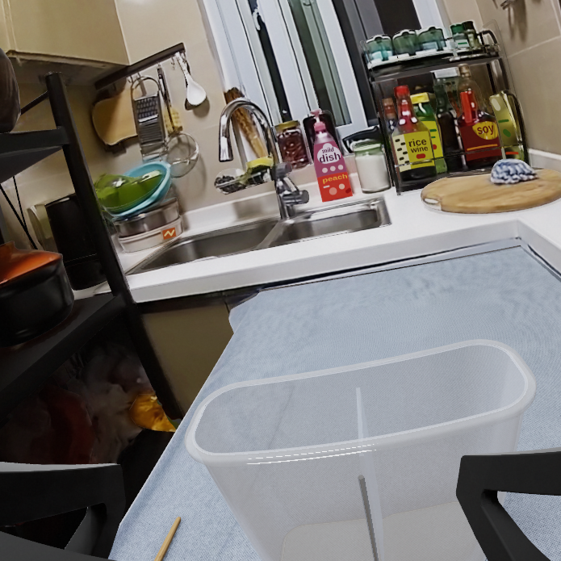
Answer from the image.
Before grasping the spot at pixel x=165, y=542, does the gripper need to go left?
Yes

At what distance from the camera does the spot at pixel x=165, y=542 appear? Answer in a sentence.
The depth is 25.9 cm.

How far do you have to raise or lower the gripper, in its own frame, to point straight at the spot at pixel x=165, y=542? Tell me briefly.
Around 15.3 cm down, I think.

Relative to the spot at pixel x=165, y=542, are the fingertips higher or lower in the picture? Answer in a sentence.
The fingertips are higher in the picture.

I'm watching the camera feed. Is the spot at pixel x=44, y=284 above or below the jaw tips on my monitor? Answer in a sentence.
In the 2D image, the spot at pixel x=44, y=284 is above the jaw tips.

